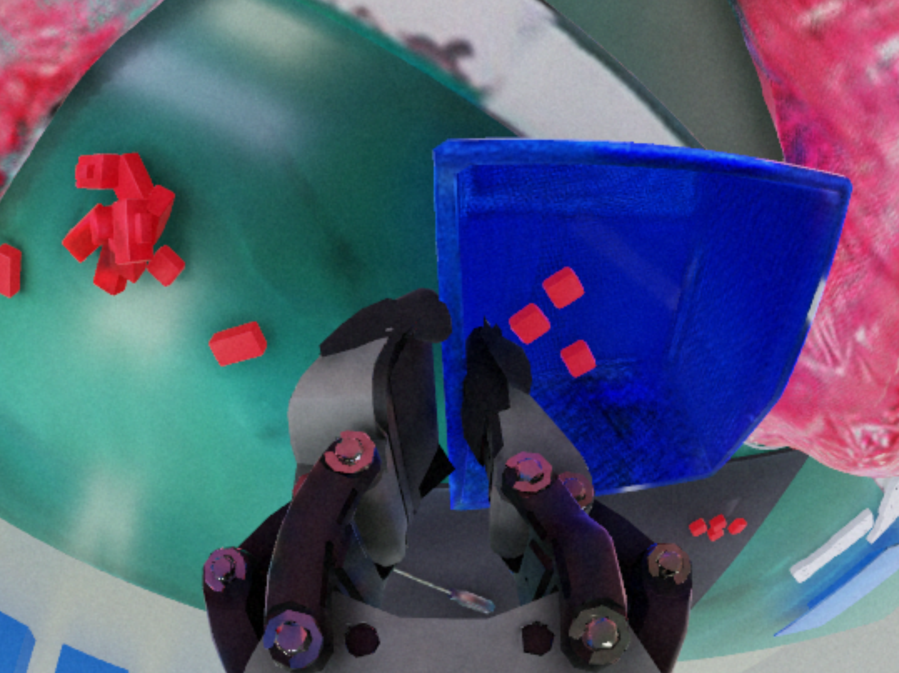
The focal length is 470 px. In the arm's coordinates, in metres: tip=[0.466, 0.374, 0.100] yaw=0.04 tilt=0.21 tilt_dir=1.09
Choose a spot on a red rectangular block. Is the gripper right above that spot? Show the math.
Red rectangular block: pixel (9, 264)
Spot straight below the gripper: (439, 275)
Offset right in the picture ≈ -0.185 m
Offset up in the picture ≈ 0.034 m
Picture right, in the arm's axes = (cos(yaw), sin(yaw)) = (cos(0.04), sin(0.04)) = (0.999, 0.040)
Picture up, in the arm's axes = (-sin(yaw), cos(yaw)) = (-0.040, 0.999)
Move = offset right × picture right + offset up × picture up = -0.185 × (0.999, 0.040) + 0.034 × (-0.040, 0.999) = (-0.186, 0.027) m
New position = tip + move = (0.466, 0.374) + (-0.186, 0.027) = (0.280, 0.401) m
Length of the move = √((-0.186)² + 0.027²) = 0.188 m
Lined up (within 0.02 m)? 0.188 ≥ 0.02, so no
